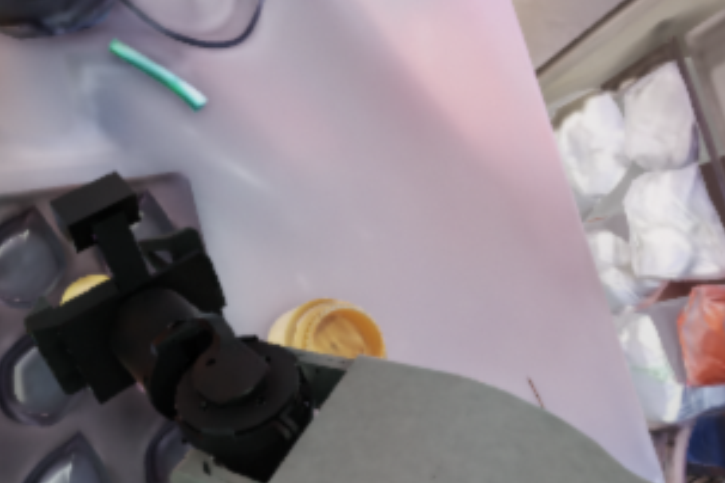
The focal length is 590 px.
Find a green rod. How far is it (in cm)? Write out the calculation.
Pixel: (168, 82)
Opposite edges: (110, 40), (202, 105)
Span in pixels = √((202 − 110)² + (105 − 40)²) = 113 px
Physical span ≈ 10.8 cm
Distance = focal length × physical span ÷ span in pixels = 590 × 10.8 ÷ 113 = 56.4 cm
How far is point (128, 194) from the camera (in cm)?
33.2
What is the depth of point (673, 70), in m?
1.207
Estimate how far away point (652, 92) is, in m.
1.242
